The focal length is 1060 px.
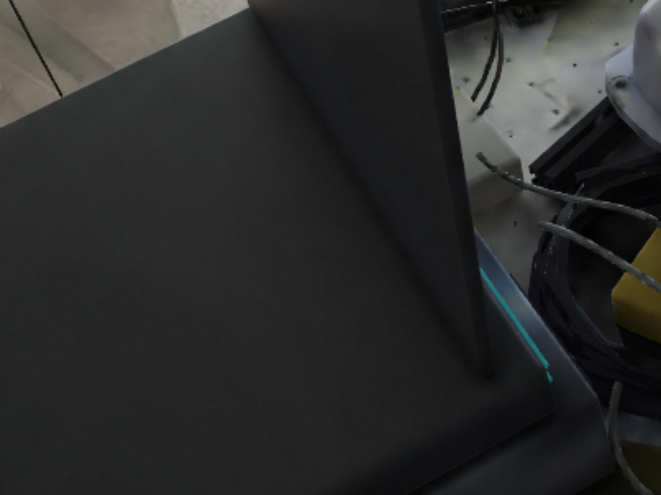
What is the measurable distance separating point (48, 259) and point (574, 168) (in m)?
0.364

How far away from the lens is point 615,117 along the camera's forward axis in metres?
0.756

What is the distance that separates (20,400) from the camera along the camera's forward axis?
624 mm

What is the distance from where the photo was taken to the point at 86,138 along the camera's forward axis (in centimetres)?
76.6

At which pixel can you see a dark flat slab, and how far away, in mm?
[205,267], 647 mm

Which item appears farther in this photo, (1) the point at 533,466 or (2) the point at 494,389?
(1) the point at 533,466

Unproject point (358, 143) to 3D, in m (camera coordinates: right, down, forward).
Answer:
(0.016, -0.059, 0.599)

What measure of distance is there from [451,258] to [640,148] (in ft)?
1.091

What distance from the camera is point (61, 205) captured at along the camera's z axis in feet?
2.380

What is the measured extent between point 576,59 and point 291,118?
271 millimetres

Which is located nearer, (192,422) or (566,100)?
(192,422)

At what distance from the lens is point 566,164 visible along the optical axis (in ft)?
2.428

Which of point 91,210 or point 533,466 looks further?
point 91,210

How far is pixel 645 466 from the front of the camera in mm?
616

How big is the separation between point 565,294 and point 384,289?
5.40 inches

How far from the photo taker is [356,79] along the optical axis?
0.532 m

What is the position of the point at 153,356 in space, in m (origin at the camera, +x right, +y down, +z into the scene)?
(-0.100, 0.062, 0.614)

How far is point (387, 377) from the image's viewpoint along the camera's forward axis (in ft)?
1.820
